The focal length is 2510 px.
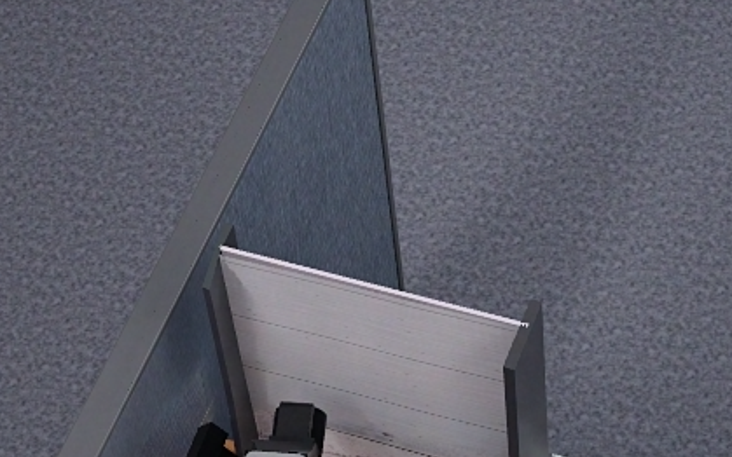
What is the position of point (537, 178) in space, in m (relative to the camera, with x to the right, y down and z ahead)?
(0.267, -0.078, 3.933)

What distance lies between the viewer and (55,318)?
384.2 centimetres

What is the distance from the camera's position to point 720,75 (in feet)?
13.22

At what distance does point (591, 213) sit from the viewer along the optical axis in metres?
3.88

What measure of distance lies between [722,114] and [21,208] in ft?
3.67

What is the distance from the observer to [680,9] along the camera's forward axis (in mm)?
4125

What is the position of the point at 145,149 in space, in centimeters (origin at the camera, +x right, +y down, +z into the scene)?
(-35.5, -12.8, 403.6)

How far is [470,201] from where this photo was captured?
3916mm

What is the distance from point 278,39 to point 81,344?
93.9cm

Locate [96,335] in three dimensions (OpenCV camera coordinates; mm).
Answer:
(-411, 164, 3815)

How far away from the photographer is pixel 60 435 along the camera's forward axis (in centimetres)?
370.8

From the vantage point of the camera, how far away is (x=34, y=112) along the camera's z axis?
410.5 centimetres

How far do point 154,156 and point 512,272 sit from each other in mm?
625

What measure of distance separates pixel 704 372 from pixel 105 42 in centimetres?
117.9

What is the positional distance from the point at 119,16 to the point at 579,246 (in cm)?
91.6

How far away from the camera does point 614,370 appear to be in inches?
145.66

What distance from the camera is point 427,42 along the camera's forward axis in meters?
4.13
